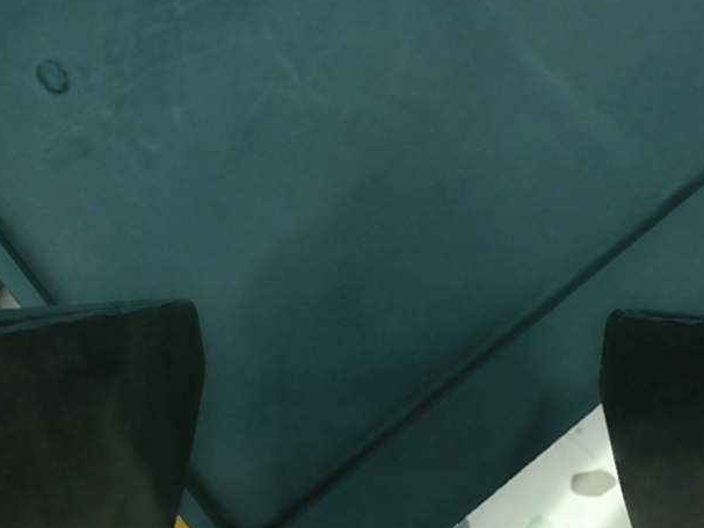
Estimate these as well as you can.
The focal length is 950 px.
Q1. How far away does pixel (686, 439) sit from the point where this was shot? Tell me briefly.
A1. From the lens, pixel (686, 439) is about 8.4 centimetres away.

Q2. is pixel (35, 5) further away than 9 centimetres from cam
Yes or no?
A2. yes

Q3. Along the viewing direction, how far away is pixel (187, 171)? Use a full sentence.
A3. From where the picture was taken, pixel (187, 171) is about 13.7 centimetres away.

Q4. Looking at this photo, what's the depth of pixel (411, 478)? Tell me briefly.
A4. The range from the camera to pixel (411, 478) is 12.9 centimetres.

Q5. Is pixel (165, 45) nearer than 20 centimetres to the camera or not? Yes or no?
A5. yes

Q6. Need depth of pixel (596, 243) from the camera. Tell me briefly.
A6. The camera's distance to pixel (596, 243) comes out to 13.6 centimetres.

